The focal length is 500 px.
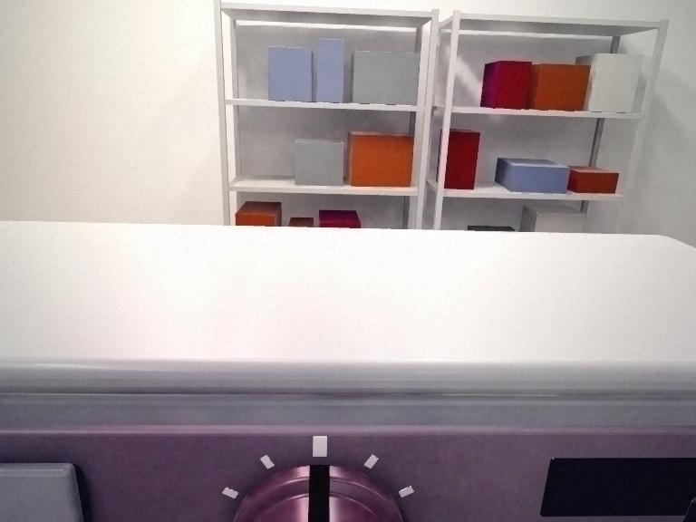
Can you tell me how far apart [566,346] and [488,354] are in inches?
0.99

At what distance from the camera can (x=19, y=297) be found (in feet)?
0.532

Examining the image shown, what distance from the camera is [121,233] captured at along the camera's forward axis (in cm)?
23.7

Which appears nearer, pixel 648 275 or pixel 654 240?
pixel 648 275

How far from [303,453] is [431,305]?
0.209 ft

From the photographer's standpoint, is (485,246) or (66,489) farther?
(485,246)

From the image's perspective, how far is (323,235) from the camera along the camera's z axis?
246 millimetres

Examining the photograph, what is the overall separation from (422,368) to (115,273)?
123 mm

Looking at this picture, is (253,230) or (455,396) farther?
(253,230)

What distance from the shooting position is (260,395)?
0.439ft

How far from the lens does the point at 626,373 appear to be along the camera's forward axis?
133 mm

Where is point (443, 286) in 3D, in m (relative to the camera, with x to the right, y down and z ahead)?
(0.036, 0.010, 0.185)

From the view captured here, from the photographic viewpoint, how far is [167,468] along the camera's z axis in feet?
0.444

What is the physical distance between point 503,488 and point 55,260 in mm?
182

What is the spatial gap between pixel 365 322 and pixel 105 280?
9.7 centimetres

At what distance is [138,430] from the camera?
0.132m

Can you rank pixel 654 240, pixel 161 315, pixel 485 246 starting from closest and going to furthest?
pixel 161 315
pixel 485 246
pixel 654 240

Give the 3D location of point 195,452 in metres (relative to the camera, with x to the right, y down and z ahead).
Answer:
(-0.041, 0.052, 0.134)

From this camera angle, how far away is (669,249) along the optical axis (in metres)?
0.243

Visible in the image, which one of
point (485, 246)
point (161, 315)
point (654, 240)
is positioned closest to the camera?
point (161, 315)

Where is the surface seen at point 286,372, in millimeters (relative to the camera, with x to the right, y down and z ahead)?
(-16, 29, 128)

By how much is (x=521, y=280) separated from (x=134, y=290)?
0.143 metres

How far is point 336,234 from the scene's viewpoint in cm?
24.9
